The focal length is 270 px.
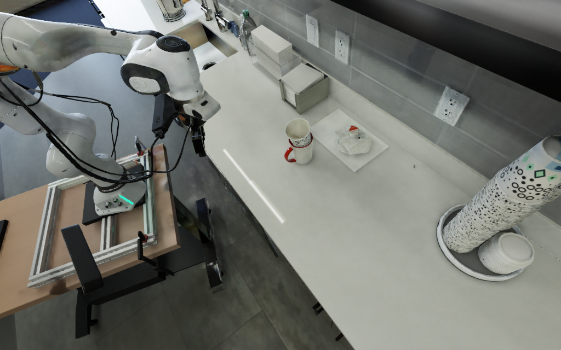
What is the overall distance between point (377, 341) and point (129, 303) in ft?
5.331

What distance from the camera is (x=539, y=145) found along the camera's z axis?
0.453 meters

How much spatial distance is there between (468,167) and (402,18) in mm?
623

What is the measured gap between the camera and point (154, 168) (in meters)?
1.333

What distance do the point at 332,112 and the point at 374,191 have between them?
16.24 inches

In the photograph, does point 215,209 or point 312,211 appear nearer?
point 312,211

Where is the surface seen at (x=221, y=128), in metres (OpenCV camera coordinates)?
(-0.270, -0.210, 1.218)

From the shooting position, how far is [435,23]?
1.180 ft

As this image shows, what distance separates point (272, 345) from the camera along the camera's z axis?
1472 mm

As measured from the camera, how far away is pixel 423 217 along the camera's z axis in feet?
2.833

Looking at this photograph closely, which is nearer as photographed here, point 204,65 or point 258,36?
point 258,36

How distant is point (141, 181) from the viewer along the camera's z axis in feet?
3.922

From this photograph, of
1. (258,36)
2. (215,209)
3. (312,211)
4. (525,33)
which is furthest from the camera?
(215,209)

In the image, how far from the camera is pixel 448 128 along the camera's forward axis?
0.808 metres

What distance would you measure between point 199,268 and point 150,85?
1.423m

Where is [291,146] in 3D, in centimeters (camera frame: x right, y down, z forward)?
(4.1, -10.4, 96.8)

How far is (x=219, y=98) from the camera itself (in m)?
1.335
